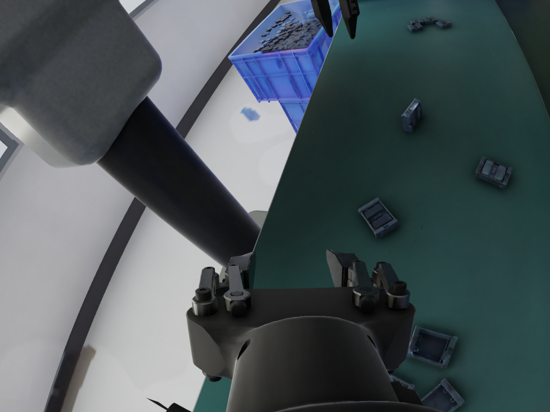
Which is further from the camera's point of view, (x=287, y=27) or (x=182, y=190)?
(x=287, y=27)

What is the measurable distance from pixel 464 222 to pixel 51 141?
1.634ft

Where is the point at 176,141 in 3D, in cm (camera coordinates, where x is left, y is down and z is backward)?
(15.3, -10.1, -46.9)

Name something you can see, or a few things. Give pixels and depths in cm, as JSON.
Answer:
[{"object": "small rectangular block", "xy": [492, 169], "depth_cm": 33.5}]

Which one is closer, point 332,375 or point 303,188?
point 332,375

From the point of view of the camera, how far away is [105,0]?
300mm

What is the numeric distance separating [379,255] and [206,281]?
269 mm

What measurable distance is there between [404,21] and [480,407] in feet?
2.47

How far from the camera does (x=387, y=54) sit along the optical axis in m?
0.56

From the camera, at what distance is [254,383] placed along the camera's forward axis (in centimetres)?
6.6

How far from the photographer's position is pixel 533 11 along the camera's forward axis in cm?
48.5

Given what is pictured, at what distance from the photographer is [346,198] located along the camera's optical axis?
0.42 metres

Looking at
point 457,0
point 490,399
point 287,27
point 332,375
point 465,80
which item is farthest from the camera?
point 287,27

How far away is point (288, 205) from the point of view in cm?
45.3

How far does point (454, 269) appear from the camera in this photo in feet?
1.00

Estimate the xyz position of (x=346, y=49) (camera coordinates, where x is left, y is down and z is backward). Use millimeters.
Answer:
(-159, -345, -626)

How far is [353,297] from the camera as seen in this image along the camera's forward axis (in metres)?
0.12

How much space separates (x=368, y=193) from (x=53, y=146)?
40.5 centimetres
